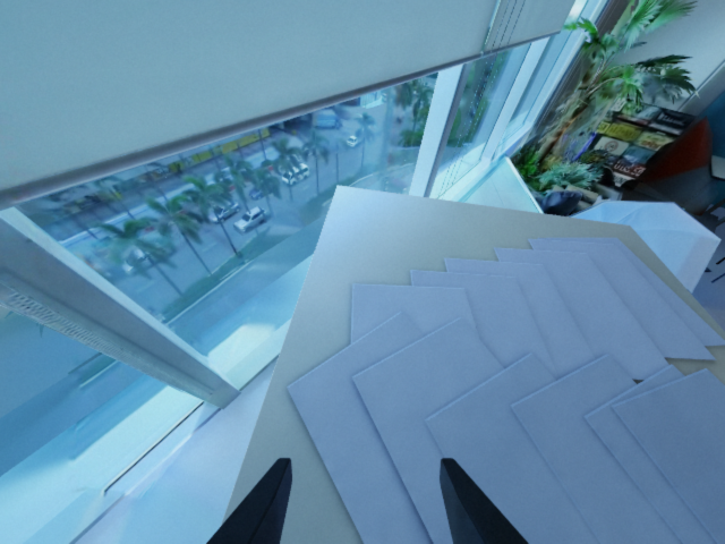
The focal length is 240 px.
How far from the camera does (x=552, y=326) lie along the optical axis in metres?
0.43

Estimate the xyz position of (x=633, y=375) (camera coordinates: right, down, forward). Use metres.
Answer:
(0.431, 0.165, 0.382)

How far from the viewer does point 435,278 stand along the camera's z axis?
478 millimetres

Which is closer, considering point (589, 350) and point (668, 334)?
point (589, 350)

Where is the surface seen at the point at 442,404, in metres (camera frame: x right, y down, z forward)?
(0.111, 0.184, 0.335)

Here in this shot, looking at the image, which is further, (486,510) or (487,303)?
(487,303)

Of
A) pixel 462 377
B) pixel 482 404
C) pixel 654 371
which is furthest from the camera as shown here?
pixel 654 371

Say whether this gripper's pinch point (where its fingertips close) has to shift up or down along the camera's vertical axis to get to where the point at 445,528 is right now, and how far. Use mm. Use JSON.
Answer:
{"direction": "down", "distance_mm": 208}

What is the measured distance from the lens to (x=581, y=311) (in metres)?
0.45

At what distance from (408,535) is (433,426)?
107mm

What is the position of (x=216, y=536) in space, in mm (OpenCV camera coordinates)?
(-34, 61, 56)

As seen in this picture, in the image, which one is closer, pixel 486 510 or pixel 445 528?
pixel 486 510

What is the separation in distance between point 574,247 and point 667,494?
0.45m

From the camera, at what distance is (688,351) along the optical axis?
0.42 metres

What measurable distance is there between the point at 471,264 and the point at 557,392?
25.4 cm

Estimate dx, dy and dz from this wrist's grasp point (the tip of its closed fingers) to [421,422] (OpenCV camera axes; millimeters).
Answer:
(78, 131, 237)

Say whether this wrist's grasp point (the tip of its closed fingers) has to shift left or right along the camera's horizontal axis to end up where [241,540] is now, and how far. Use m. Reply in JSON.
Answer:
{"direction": "left", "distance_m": 0.029}

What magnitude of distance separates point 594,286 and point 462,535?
62.1cm

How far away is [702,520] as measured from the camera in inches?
10.92

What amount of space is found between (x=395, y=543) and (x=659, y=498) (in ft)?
1.06

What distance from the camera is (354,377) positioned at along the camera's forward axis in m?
0.35

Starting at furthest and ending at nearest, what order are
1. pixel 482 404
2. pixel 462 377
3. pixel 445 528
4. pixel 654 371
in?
pixel 654 371
pixel 462 377
pixel 482 404
pixel 445 528

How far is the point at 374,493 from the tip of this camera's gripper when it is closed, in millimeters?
268

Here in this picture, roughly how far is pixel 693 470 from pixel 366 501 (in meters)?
0.42

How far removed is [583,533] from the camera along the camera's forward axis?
0.871 feet

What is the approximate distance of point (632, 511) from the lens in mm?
279

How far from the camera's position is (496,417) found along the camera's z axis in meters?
0.33
